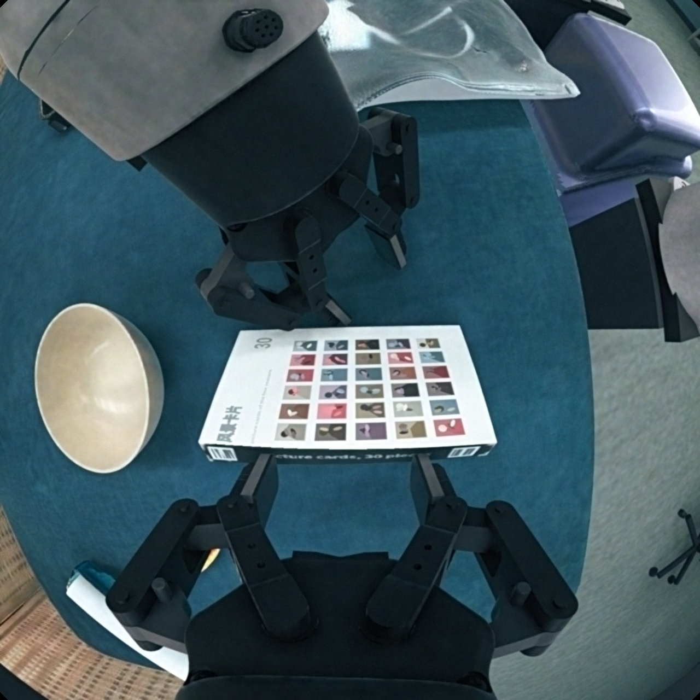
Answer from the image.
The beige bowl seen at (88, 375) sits 22.5 cm from the camera.
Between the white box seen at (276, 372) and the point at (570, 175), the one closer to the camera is the white box seen at (276, 372).
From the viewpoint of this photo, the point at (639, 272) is 26.1 cm away.
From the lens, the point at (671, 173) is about 29.8 cm away.
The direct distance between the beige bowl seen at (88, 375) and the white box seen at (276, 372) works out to 18.1 cm.
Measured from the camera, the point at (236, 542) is 8.9 cm away.
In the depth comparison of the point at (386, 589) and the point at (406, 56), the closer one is the point at (386, 589).
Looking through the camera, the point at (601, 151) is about 30.3 cm away.
